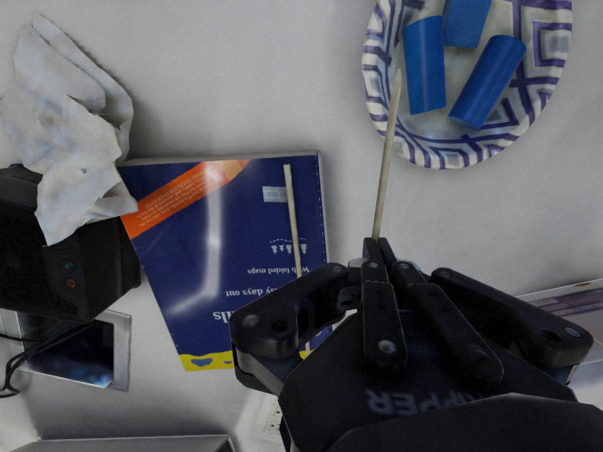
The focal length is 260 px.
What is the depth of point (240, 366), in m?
0.09
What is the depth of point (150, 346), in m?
0.36
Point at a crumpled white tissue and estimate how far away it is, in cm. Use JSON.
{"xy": [82, 123], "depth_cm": 19.6}
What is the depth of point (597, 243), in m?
0.29
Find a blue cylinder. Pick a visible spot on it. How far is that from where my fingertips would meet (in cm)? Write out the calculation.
Where the fingertips would meet: at (373, 249), depth: about 17.3 cm
Blue cylinder: at (430, 79), depth: about 19.8 cm
Ahead = object depth - fingertip depth = 19.8 - 17.3 = 2.5 cm
Right of the fingertips: about 4.7 cm
Down from the fingertips: about -13.1 cm
Total distance = sqrt(ahead^2 + right^2 + down^2) = sqrt(2.5^2 + 4.7^2 + (-13.1)^2) = 14.1 cm
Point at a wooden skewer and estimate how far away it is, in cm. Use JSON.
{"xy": [382, 192], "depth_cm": 15.2}
